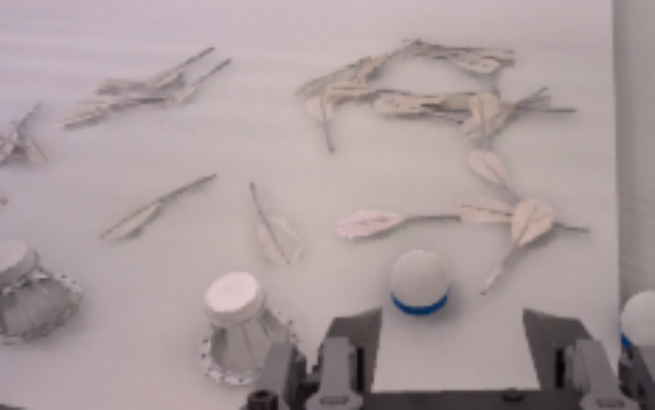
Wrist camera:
Between the point at column 361, row 332 and the white feather at column 364, row 223, the one more in the foreground is the point at column 361, row 332.
The point at column 524, row 74 has a depth from the camera of four hundred forty-five millimetres.
The camera sees the point at column 543, row 169 at a depth of three hundred sixty-one millimetres.
Measured point to point, the point at column 510, row 262 and the white feather at column 364, row 223 are eighty millimetres apart.
From the look of it, the point at column 257, row 82 is four hundred seventy-nine millimetres from the camera.
The point at column 321, row 293 has a depth from the camera of three hundred thirteen millimetres.
